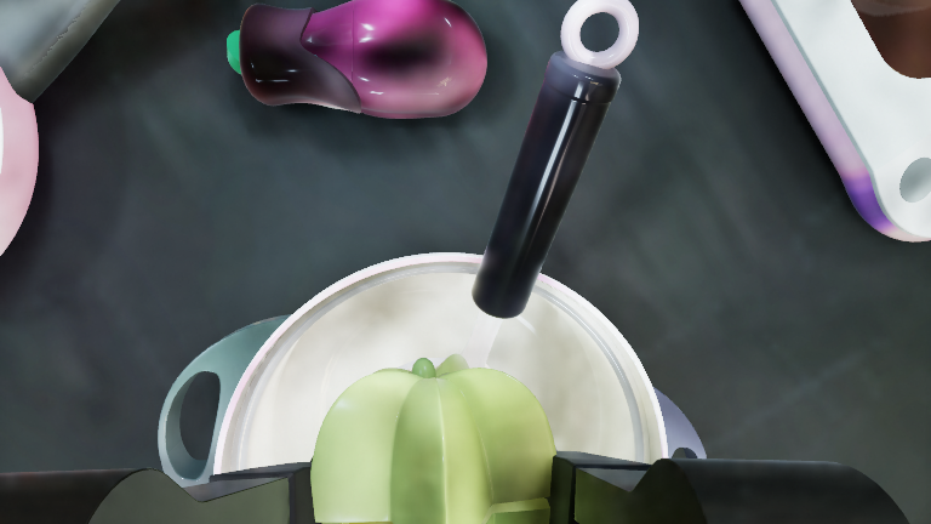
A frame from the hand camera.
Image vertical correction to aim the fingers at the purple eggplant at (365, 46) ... up
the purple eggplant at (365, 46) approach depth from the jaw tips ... 0.034 metres
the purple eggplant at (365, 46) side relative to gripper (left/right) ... left
